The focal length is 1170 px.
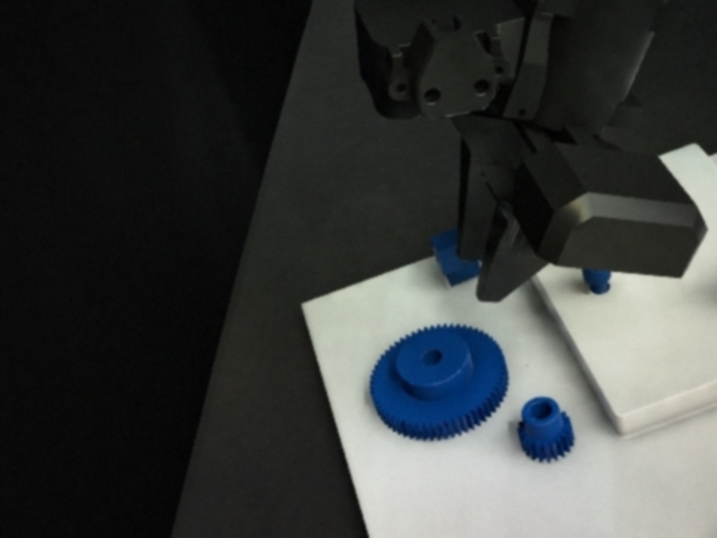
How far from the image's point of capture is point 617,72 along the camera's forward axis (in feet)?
1.439

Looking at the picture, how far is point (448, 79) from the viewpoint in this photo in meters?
0.407

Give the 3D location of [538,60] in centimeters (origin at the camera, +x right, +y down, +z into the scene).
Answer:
(6.6, -7.6, 42.6)

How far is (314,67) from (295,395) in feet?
0.978

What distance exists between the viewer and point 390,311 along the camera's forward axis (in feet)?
1.894

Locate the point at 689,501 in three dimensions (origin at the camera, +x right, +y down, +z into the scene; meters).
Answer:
(0.128, 0.090, 0.452)

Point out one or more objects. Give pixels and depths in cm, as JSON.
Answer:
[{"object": "large blue gear", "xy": [432, 392], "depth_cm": 50.8}, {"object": "small blue gear", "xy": [551, 437], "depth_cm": 47.9}]

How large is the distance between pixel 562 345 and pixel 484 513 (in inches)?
3.74

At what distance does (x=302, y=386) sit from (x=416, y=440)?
0.251 ft

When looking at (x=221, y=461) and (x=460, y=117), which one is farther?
(x=221, y=461)

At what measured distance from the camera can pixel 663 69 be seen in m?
0.678

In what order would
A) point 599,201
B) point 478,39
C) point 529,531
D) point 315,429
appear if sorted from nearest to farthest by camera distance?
point 599,201
point 478,39
point 529,531
point 315,429

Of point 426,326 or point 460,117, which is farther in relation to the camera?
point 426,326

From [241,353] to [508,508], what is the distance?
0.589 feet

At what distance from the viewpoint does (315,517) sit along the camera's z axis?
0.503m

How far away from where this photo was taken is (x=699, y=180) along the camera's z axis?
1.864ft

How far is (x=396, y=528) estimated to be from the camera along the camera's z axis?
479 millimetres

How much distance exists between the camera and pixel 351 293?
595 mm
